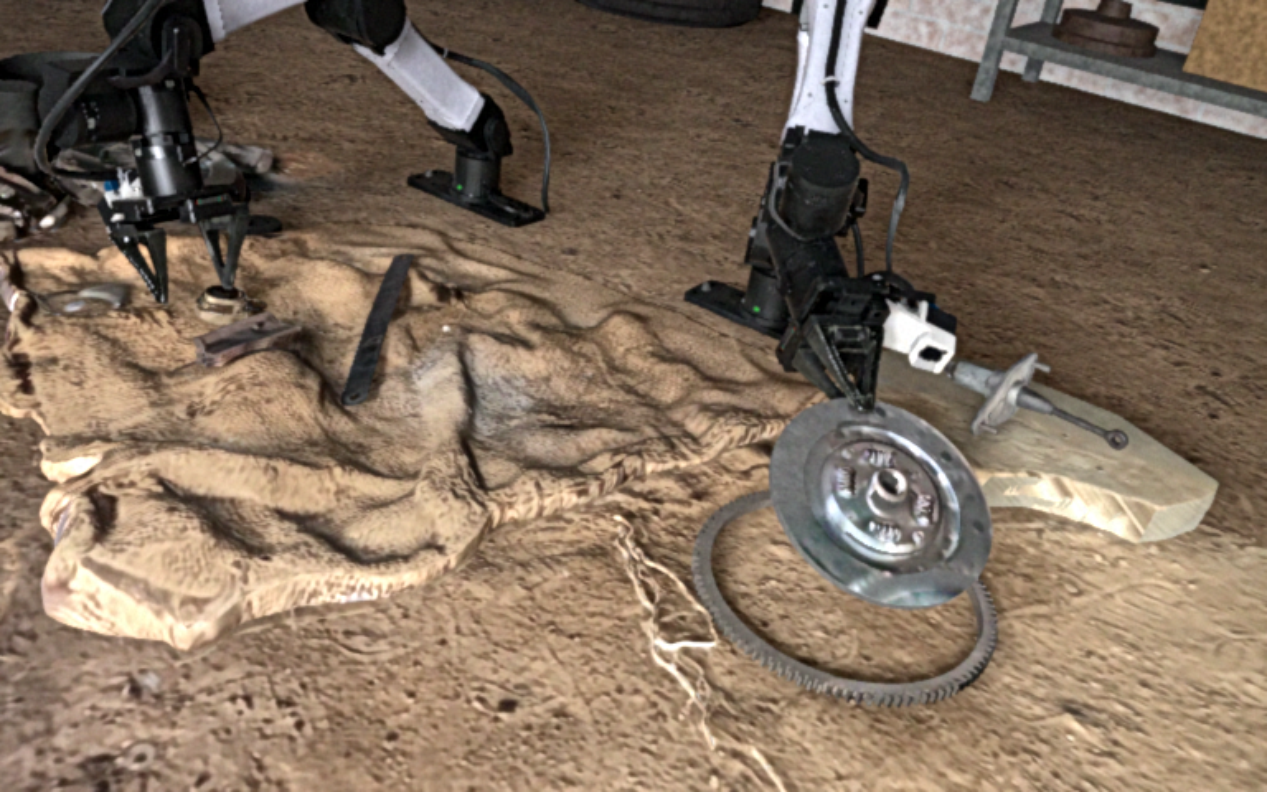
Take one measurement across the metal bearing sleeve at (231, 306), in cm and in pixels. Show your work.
Physical span ≈ 5.8 cm
Endpoints: (196, 300), (252, 310)
Span in pixels = √((252 - 196)² + (310 - 300)²) = 57 px
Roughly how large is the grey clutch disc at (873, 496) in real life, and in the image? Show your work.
Physical span ≈ 17.8 cm
Endpoints: (794, 417), (966, 589)
Span in pixels = √((966 - 794)² + (589 - 417)²) = 243 px
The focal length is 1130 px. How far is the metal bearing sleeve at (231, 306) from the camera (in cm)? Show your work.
Depth = focal length · physical span / span in pixels = 1130 · 5.8 / 57 = 115.0 cm
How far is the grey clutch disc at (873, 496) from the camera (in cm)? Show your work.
Depth = focal length · physical span / span in pixels = 1130 · 17.8 / 243 = 82.8 cm
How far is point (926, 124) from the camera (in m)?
2.361
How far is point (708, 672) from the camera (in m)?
0.814
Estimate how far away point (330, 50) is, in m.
2.190
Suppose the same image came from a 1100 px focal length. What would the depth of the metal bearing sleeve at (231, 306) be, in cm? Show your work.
Depth = focal length · physical span / span in pixels = 1100 · 5.8 / 57 = 111.9 cm
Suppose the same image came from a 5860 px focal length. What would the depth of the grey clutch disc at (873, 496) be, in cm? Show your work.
Depth = focal length · physical span / span in pixels = 5860 · 17.8 / 243 = 429.3 cm
